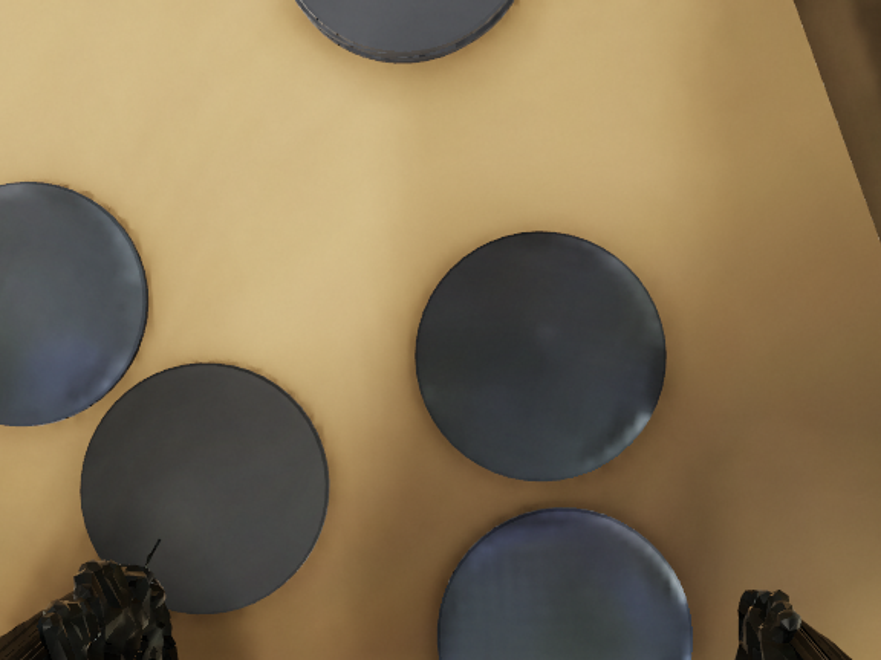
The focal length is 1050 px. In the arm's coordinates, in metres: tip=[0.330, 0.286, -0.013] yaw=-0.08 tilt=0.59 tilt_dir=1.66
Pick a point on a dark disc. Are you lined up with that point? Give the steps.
Dark disc: at (61, 291)
Spot straight below the gripper: (506, 550)
Offset right in the picture ~ -0.074 m
Offset up in the picture ~ 0.037 m
Picture right, in the arm's axes = (cos(yaw), sin(yaw)) = (cos(-0.08), sin(-0.08)) = (0.997, -0.080)
Picture up, in the arm's axes = (-sin(yaw), cos(yaw)) = (0.080, 0.997)
Move = offset right * picture right + offset up * picture up = -0.074 * (0.997, -0.080) + 0.037 * (0.080, 0.997) = (-0.071, 0.043) m
Target = tip + move = (0.330, 0.286) + (-0.071, 0.043) = (0.259, 0.329) m
Length of the move = sqrt((-0.071)**2 + 0.043**2) = 0.083 m
Lined up (within 0.02 m)? 0.083 >= 0.02, so no
